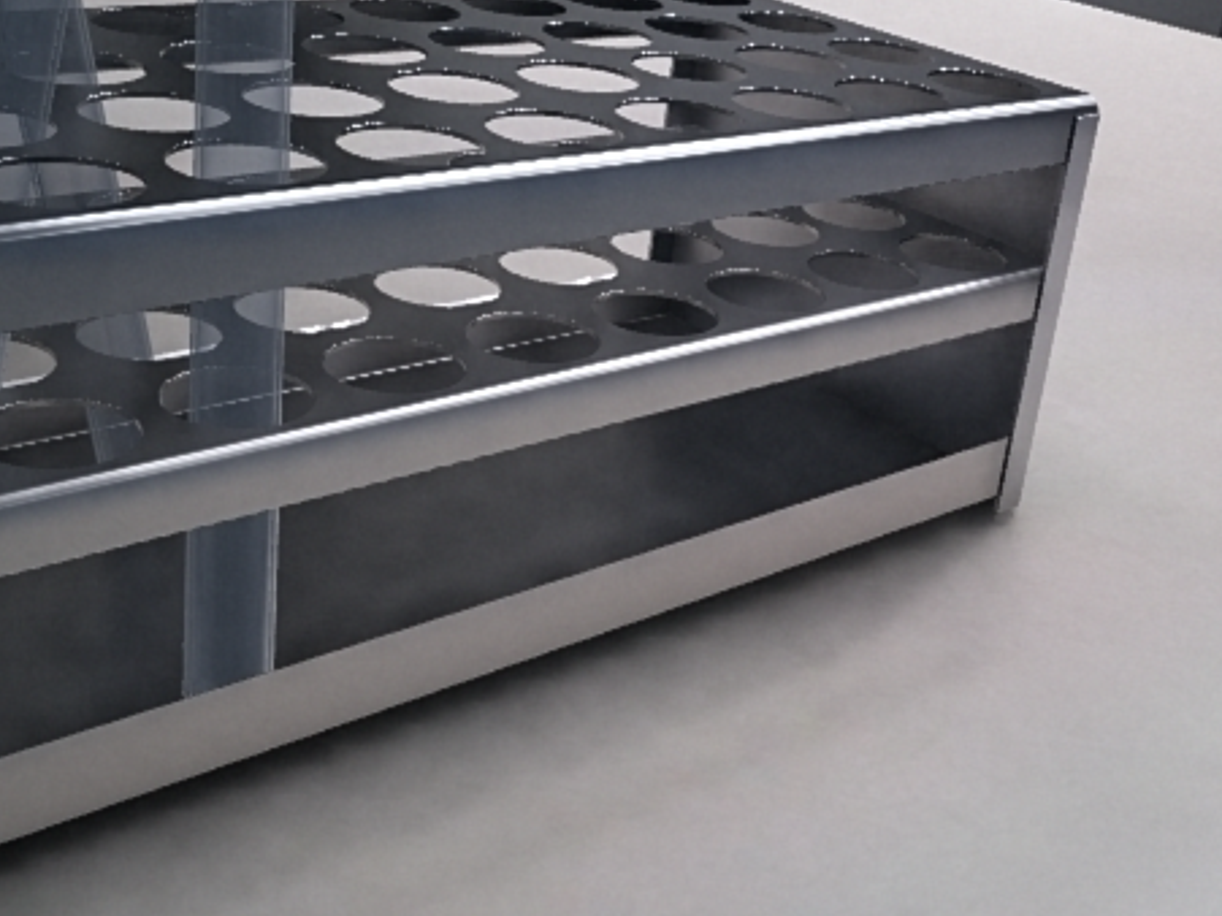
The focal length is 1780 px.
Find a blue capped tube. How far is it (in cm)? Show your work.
Position in the image: (258, 153)
Endpoints: (195, 62), (291, 62)
Size in the image = 291 - 195 = 96 px
Physical size: about 1.2 cm
Distance from the camera = focal length * physical size / size in the image = 1780 * 1.2 / 96 = 22.2 cm
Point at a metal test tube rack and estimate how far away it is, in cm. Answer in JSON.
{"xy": [613, 478], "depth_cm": 34.9}
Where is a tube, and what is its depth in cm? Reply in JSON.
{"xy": [9, 77], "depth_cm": 23.5}
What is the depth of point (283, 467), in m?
0.238
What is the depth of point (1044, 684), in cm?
30.4
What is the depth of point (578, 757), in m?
0.268
